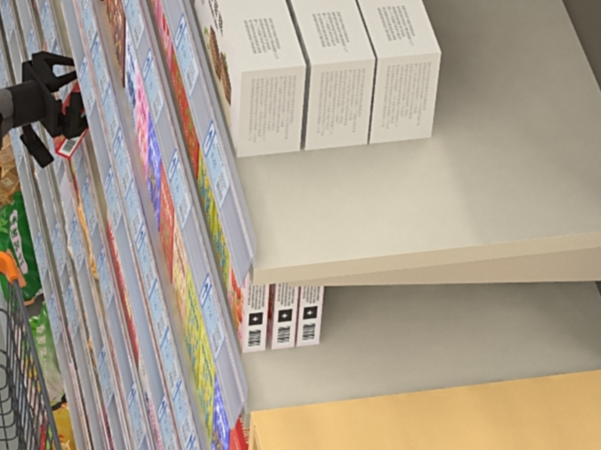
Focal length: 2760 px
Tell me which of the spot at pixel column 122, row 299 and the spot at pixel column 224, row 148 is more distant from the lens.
The spot at pixel column 122, row 299 is farther.
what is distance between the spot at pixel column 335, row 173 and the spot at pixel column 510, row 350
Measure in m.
I'd say 0.28 metres.
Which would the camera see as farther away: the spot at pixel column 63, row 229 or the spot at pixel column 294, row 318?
Looks like the spot at pixel column 63, row 229.
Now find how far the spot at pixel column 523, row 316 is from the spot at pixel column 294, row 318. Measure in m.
Around 0.25 metres, point to point.
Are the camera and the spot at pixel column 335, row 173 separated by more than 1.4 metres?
Yes.
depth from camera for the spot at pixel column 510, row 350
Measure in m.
Somewhere near 2.78 metres.
